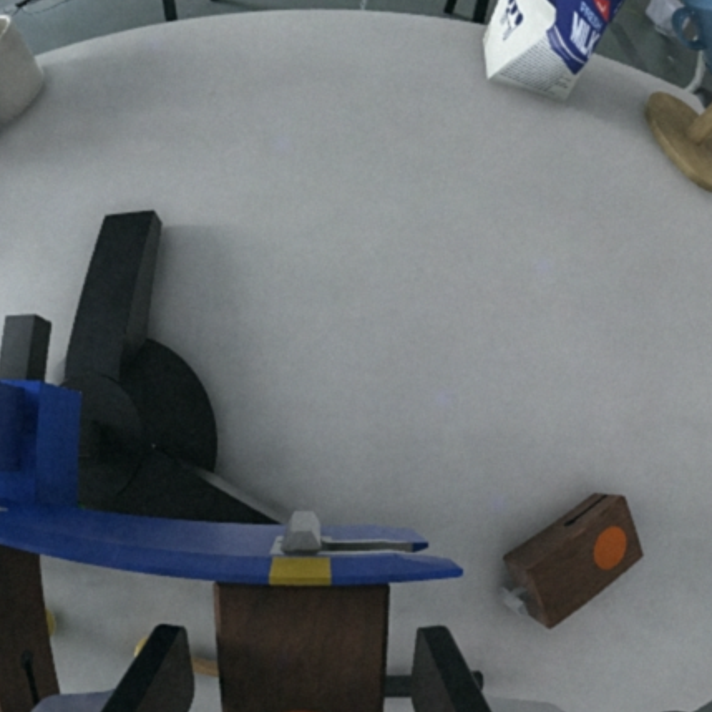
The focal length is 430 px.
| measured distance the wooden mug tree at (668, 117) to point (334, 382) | 39.8 cm |
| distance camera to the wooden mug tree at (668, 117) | 28.4 cm |
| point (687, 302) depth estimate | 25.0 cm |
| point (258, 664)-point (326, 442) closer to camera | Point (258, 664) |
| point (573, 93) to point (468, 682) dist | 40.1 cm |
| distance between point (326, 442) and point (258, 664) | 13.9 cm |
